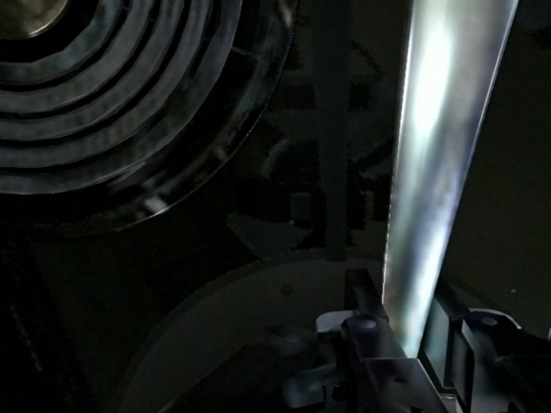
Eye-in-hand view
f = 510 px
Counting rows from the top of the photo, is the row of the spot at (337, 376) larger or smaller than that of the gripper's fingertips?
larger
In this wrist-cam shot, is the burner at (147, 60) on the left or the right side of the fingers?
left
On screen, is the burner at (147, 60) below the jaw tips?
no
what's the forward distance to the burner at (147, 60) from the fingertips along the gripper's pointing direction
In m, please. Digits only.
0.05
